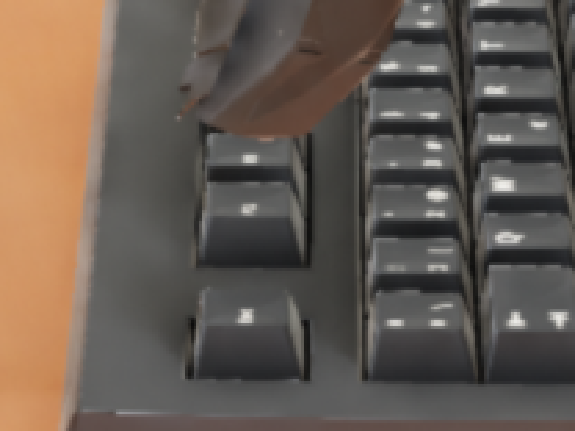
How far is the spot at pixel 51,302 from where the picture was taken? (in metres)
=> Around 0.784m
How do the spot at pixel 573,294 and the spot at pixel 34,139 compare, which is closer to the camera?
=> The spot at pixel 573,294
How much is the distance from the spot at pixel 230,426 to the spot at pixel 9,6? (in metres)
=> Around 0.227m
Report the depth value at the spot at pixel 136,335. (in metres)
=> Around 0.713m
